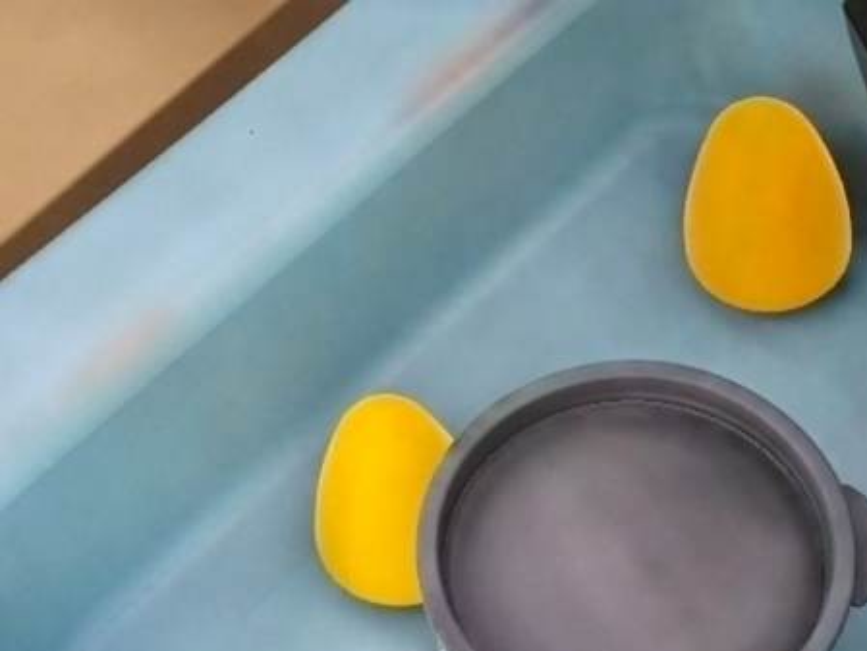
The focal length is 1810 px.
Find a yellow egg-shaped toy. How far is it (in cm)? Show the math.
Pixel: (750, 250)
Opposite edges: (767, 99), (767, 311)
Size in the image = 311 - 99 = 212 px
Physical size ≈ 4.3 cm
Distance from the camera = focal length × physical size / size in the image = 1810 × 4.3 / 212 = 36.7 cm
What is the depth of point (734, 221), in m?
0.34
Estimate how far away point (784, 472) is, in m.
0.28
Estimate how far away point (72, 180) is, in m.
0.49
